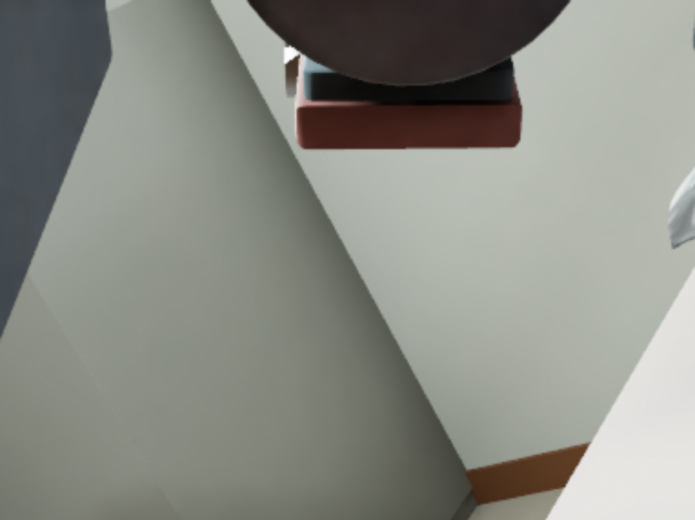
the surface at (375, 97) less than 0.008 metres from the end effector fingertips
No.
